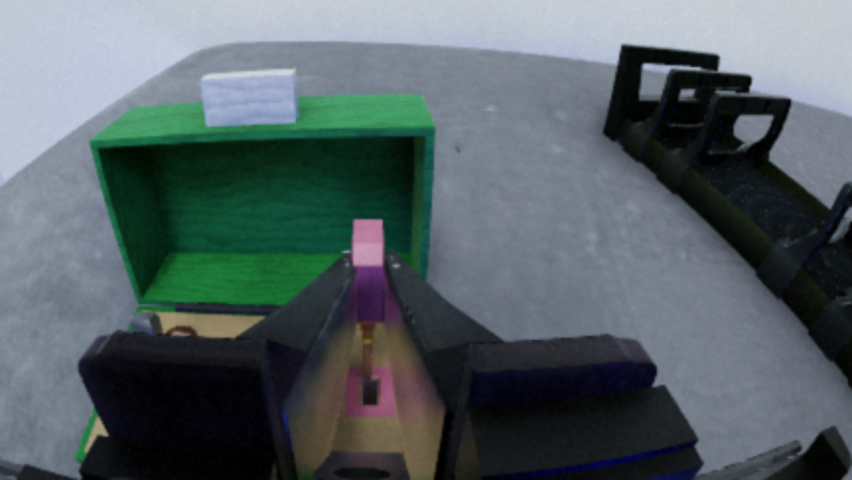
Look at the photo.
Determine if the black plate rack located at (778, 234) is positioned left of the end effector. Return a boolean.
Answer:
false
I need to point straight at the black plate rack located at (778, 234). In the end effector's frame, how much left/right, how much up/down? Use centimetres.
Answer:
right 26.7 centimetres, down 3.7 centimetres
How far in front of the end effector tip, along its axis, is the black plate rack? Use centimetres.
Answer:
8.6 centimetres
